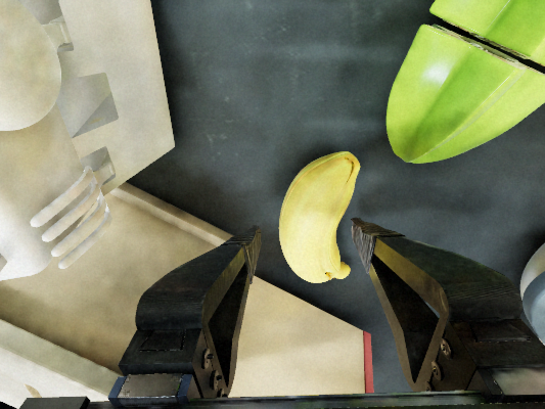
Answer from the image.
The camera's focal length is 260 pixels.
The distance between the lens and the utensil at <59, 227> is 7.6 cm.
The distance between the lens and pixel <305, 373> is 15.9 cm.
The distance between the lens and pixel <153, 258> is 16.8 cm.
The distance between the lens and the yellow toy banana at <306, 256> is 14.2 cm.
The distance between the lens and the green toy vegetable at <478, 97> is 7.3 cm.
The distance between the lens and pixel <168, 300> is 7.7 cm.
